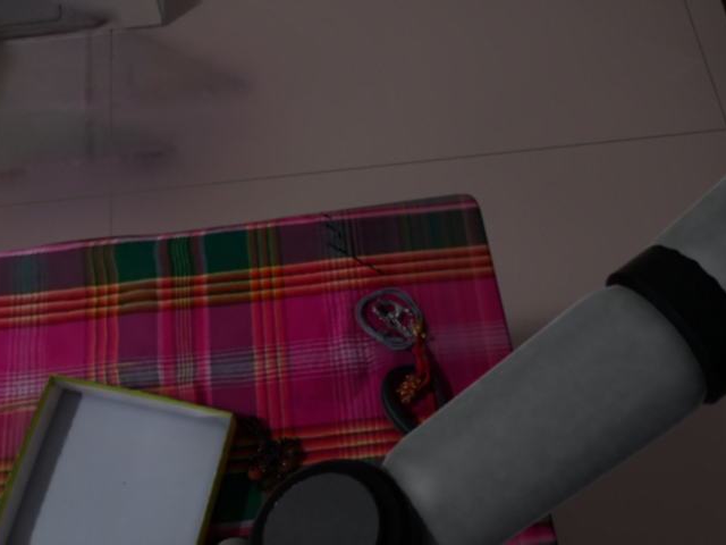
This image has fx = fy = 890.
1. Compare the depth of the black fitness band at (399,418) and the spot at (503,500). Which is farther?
The black fitness band at (399,418)
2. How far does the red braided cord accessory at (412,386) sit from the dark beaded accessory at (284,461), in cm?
Roughly 11.9 cm
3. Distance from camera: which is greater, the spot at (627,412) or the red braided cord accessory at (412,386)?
The red braided cord accessory at (412,386)
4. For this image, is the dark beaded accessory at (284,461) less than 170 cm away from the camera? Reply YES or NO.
YES
